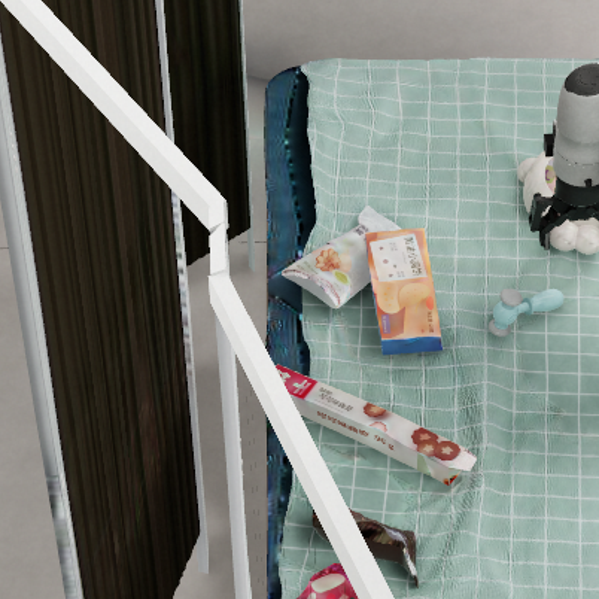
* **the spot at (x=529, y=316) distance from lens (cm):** 341
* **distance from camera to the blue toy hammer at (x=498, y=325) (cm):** 337
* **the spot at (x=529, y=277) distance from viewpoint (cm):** 346
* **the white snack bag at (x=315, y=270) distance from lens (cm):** 343
